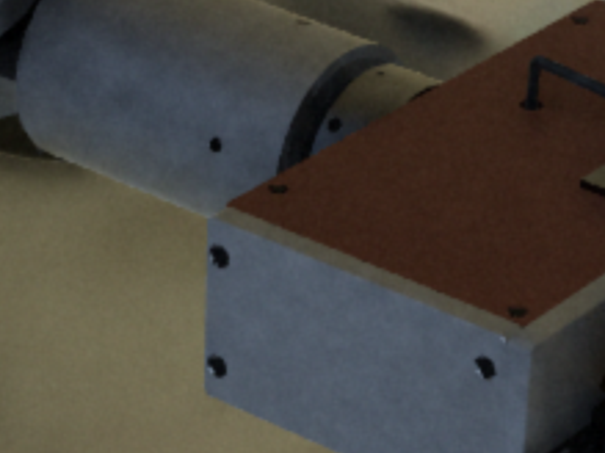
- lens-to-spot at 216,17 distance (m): 0.767
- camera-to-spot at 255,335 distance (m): 0.694
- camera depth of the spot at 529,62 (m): 0.760
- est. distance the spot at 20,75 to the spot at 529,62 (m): 0.121
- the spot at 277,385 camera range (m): 0.696
